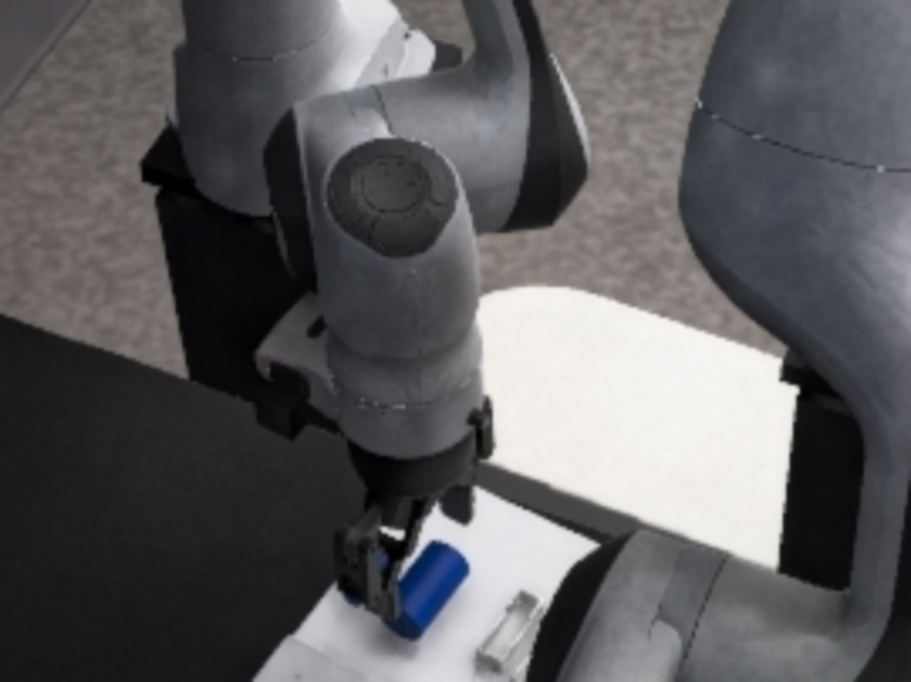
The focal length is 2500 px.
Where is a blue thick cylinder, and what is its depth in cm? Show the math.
Position in the image: (420, 582)
Endpoints: (393, 630), (455, 549)
Apparent size = √((455 - 393)² + (630 - 549)²) = 102 px
True size ≈ 6.5 cm
Distance from the camera = focal length · true size / apparent size = 2500 · 6.5 / 102 = 159.3 cm
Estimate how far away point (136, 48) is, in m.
3.129
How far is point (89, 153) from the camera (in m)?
3.017
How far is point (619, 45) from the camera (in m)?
3.097
